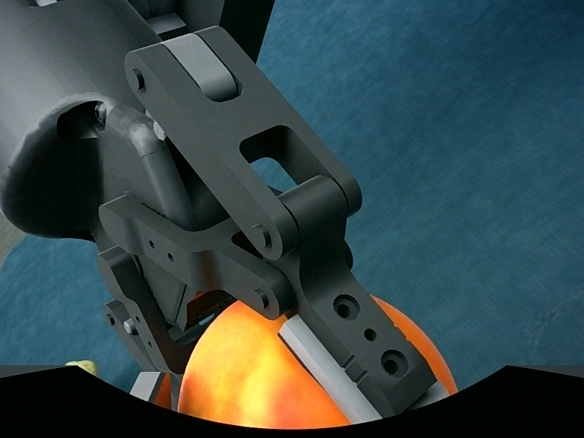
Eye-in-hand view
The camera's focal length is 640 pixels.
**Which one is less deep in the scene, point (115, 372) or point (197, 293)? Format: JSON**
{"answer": "point (197, 293)"}

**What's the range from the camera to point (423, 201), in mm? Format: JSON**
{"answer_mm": 484}

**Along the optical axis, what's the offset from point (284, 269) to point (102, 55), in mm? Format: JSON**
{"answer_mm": 39}

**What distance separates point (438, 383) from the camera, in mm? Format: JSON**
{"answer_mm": 147}

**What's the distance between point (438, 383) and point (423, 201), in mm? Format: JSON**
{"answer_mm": 347}

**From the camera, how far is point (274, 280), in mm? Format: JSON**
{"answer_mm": 143}

